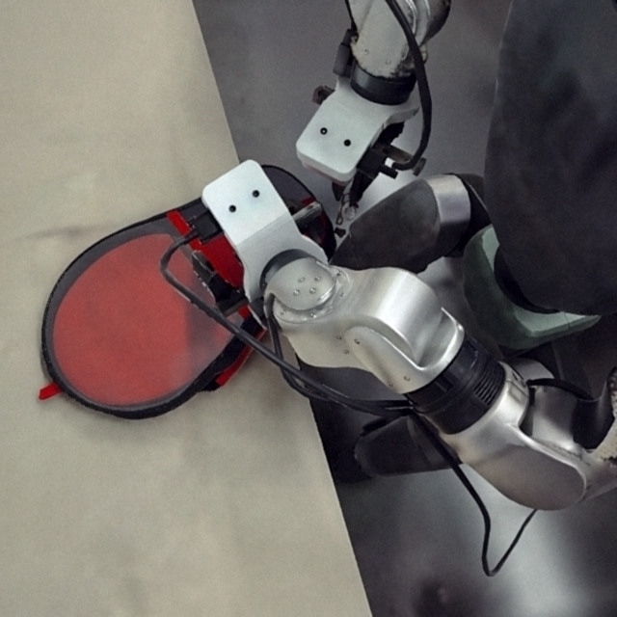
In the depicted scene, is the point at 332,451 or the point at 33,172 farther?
the point at 332,451

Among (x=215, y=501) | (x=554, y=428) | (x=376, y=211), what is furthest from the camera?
(x=376, y=211)

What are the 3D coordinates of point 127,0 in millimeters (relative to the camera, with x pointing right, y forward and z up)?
(-203, 704, 346)

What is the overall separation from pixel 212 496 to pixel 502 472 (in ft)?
0.81

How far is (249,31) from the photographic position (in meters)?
1.65

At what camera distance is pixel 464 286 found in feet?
2.28

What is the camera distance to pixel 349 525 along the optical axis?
4.109 feet

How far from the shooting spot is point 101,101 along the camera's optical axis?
2.169 ft

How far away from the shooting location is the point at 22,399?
0.56 m

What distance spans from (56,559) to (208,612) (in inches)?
5.29

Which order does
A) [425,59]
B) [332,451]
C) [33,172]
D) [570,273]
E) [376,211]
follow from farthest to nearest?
[332,451], [376,211], [33,172], [425,59], [570,273]

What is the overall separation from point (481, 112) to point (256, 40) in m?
0.61

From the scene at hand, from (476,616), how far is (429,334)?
1.02m

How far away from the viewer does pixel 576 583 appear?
3.955 feet

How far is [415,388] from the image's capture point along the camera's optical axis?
388mm

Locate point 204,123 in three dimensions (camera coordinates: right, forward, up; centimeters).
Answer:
(-10.7, 64.8, 19.1)

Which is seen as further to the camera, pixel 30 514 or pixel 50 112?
pixel 50 112

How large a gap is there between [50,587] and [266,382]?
0.793 feet

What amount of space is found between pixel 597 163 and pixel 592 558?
1.13 metres

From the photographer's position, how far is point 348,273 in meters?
0.42

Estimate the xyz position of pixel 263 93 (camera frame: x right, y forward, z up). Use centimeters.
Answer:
(-11.4, 158.9, 54.4)

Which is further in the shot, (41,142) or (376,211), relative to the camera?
(376,211)

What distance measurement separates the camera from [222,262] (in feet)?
1.86
